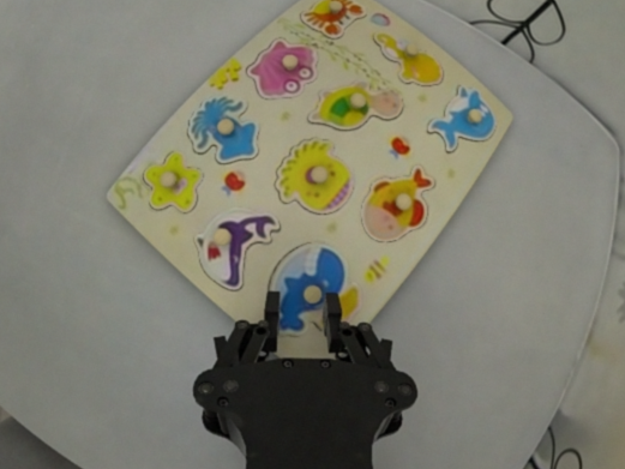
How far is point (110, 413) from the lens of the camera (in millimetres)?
224

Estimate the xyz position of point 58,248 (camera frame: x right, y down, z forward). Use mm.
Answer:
(-227, 13, 227)

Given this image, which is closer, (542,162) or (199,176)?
(199,176)

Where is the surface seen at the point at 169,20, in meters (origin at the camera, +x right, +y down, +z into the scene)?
(-0.134, -0.208, 0.244)

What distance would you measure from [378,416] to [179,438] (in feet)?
0.714

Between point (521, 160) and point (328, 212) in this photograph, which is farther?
point (521, 160)

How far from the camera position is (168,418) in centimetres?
22.9

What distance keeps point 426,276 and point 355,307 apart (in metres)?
0.066

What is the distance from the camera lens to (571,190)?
0.270 m

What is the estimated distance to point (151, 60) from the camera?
9.49 inches

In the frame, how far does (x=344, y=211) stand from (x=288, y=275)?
0.063 metres

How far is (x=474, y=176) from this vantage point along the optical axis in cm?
25.0

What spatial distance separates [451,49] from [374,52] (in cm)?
8.8

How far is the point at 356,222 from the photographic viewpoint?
24.0cm

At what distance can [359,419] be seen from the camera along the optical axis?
4.15 inches

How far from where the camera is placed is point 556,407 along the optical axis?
26.0cm
